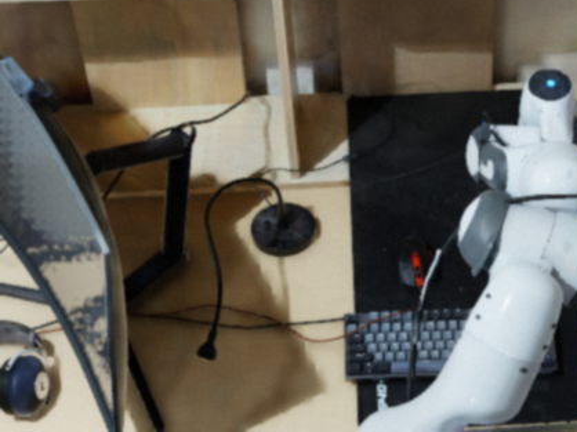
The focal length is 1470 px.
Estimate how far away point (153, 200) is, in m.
2.77
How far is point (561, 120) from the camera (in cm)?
229.4
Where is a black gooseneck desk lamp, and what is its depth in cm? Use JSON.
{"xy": [269, 238], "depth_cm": 267.4}
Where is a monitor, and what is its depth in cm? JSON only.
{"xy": [36, 152], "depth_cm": 220.5}
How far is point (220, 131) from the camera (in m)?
2.88
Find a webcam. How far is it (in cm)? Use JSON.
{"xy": [39, 90], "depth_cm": 218.1}
